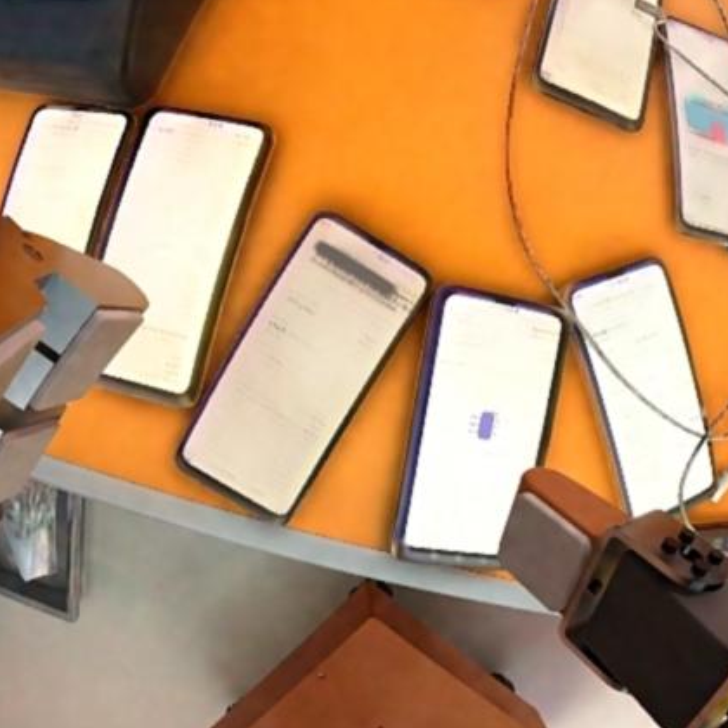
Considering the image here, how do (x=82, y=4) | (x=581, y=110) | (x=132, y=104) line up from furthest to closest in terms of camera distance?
(x=581, y=110), (x=132, y=104), (x=82, y=4)

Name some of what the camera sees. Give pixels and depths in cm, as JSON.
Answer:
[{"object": "phone", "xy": [283, 347], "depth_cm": 29.8}]

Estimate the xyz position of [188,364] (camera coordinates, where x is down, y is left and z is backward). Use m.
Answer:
(-0.002, 0.100, -0.295)

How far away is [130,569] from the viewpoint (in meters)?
1.156

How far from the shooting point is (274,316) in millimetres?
296

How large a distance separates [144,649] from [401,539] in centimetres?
121.9

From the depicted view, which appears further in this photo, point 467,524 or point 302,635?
point 302,635

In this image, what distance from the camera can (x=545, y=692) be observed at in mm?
1219

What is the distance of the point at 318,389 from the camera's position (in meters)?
0.300

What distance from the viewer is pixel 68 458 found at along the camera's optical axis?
0.304 meters

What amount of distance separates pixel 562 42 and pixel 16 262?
0.350 metres

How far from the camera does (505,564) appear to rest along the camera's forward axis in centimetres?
12.6

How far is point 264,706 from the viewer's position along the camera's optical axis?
888 mm

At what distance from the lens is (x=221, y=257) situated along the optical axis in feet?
0.962

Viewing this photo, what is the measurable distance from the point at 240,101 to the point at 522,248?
19.6 cm

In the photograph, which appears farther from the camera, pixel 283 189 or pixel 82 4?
pixel 283 189

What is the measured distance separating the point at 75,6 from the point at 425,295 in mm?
254

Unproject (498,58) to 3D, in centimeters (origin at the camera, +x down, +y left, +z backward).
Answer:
(-20.5, -8.1, -30.6)
